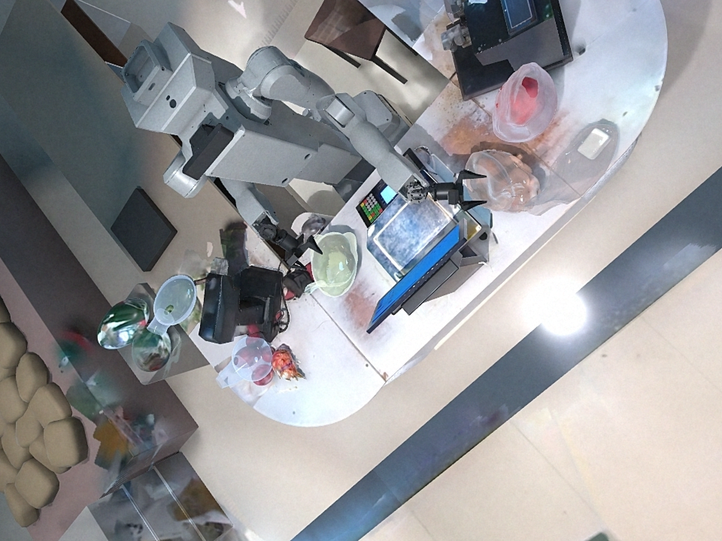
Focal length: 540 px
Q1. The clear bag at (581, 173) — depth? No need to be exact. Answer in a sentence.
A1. From where the picture was taken, the clear bag at (581, 173) is about 6 ft away.

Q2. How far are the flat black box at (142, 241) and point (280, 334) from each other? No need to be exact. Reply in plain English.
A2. Straight-line distance, the flat black box at (142, 241) to point (280, 334): 3 ft.

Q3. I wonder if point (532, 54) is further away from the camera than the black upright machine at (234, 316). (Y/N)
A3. N

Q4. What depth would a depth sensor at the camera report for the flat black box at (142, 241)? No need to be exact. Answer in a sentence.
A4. The flat black box at (142, 241) lies at roughly 9 ft from the camera.

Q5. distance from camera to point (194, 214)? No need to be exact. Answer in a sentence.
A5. Along the camera's viewing axis, point (194, 214) is 8 ft out.

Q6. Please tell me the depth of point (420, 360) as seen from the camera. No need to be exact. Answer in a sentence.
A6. The image puts point (420, 360) at a depth of 9 ft.

